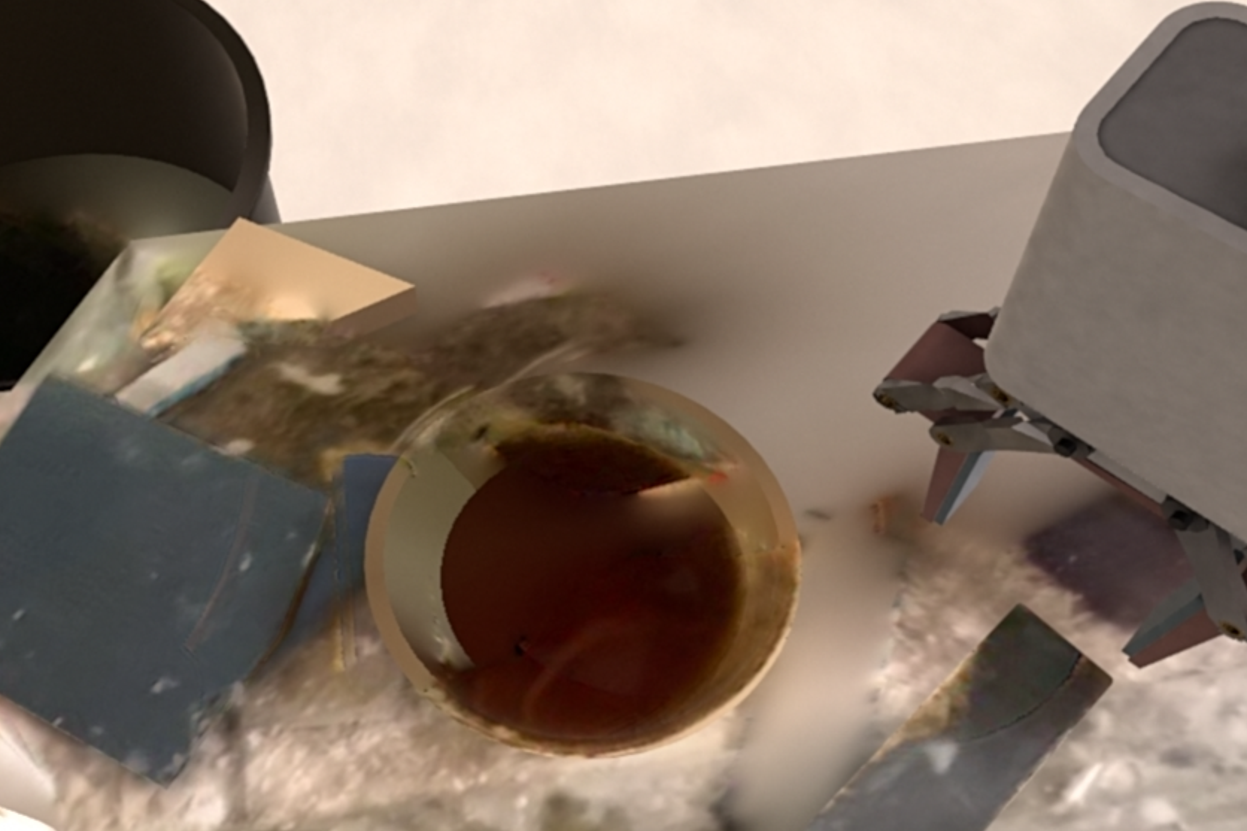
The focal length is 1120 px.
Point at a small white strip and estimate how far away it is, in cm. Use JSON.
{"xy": [191, 385], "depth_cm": 54.6}
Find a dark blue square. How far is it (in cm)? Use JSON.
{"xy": [46, 587], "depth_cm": 49.7}
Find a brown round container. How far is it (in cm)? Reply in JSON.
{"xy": [600, 615], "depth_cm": 46.9}
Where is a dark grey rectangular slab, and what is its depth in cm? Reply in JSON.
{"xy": [950, 798], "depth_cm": 43.0}
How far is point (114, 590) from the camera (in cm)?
49.4
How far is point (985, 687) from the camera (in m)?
0.453
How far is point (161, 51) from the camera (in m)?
0.932
